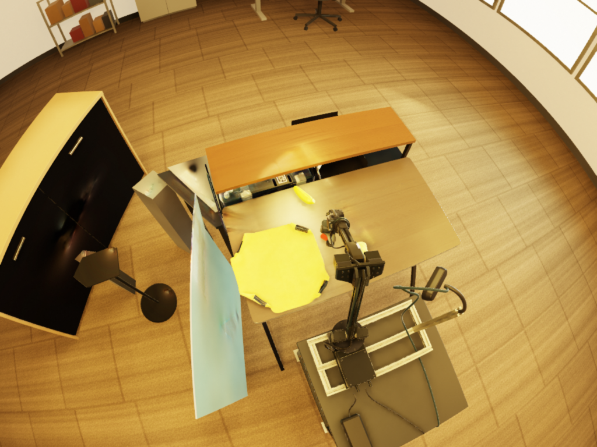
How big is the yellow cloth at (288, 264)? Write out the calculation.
Real span ≈ 29.9 cm
Endpoints: (236, 281), (321, 254)
Span in the image = √((321 − 236)² + (281 − 254)²) = 89 px
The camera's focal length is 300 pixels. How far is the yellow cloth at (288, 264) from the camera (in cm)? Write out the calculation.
Depth = focal length × real span ÷ span in the image = 300 × 29.9 ÷ 89 = 100.8 cm
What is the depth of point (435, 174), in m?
2.14
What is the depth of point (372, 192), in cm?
114.5
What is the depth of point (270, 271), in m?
0.98
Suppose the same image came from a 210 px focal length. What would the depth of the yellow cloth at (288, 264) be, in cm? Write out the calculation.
Depth = focal length × real span ÷ span in the image = 210 × 29.9 ÷ 89 = 70.6 cm
